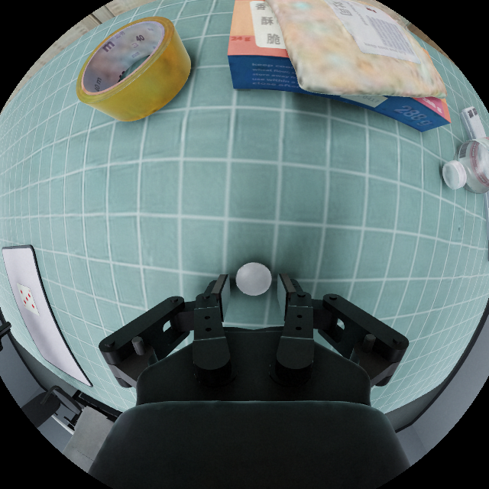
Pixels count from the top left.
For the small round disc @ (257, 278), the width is 2.9 cm.
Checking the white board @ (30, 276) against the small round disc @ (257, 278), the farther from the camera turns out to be the white board.
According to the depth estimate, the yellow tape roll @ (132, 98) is 9.3 cm from the camera.
